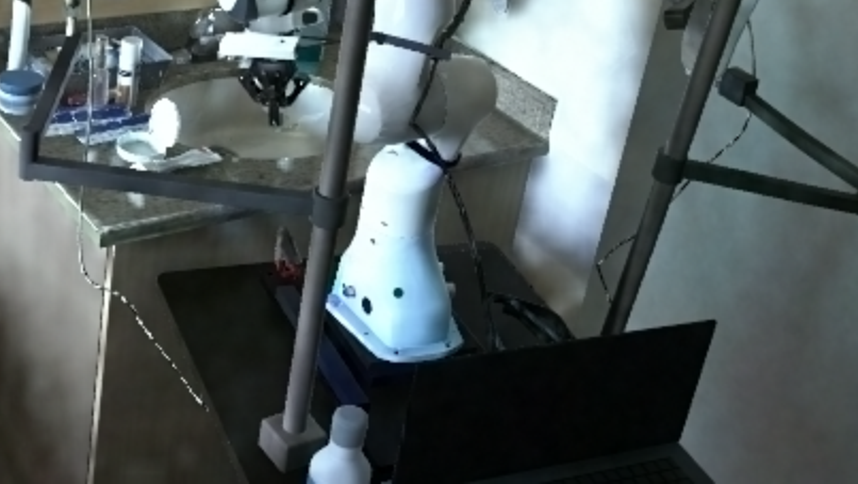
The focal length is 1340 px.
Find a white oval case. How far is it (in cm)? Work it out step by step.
Position in the image: (165, 111)
Endpoints: (127, 160), (178, 114)
Size in pixels = √((178 − 127)² + (160 − 114)²) = 69 px
True size ≈ 10.7 cm
Distance = focal length × true size ÷ size in pixels = 1340 × 10.7 ÷ 69 = 207.8 cm
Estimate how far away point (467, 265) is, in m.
2.202
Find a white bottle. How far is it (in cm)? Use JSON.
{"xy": [352, 423], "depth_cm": 159.4}
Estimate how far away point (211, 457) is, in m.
2.307
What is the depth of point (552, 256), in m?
2.487
